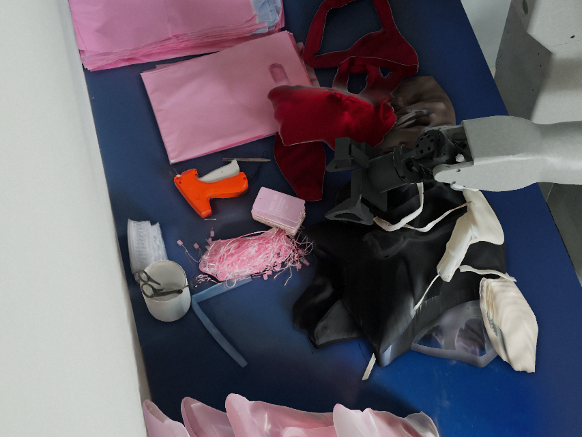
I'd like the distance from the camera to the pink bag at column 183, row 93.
209 centimetres

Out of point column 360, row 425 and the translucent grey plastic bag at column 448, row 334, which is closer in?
Point column 360, row 425

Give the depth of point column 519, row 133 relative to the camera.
171 centimetres

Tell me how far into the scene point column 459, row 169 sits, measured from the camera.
169 centimetres

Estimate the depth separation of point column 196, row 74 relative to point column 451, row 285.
29 centimetres

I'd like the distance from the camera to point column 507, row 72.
210 centimetres

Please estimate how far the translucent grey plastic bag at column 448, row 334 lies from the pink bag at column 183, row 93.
70 centimetres

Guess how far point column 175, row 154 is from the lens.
202 centimetres

